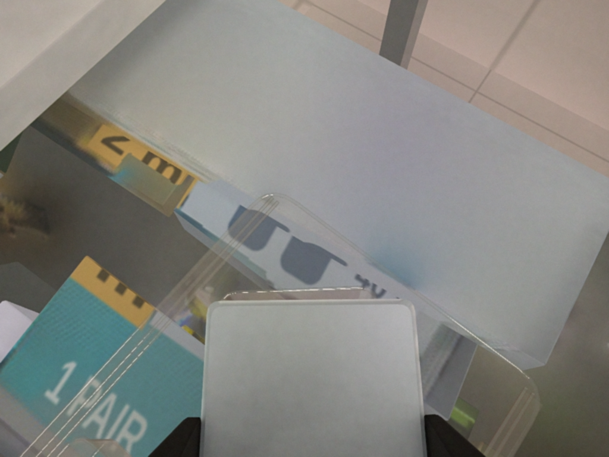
Prompt: How far does the point at 288,351 sit from the point at 37,64? Measure in mm.
Response: 172

Prompt: Tell me which of the point at 64,83 and the point at 297,360 is more distant from the lens.
Response: point at 64,83

Prompt: How far away from the viewer does the point at 349,341 sit? Measure in mm.
Response: 106

Prompt: ok so the point at 322,316 and the point at 37,64, which one is further away from the camera in this shot
Response: point at 37,64

Prompt: How far off is the point at 77,80 from whoever took this picture? Measure in mm.
Response: 226

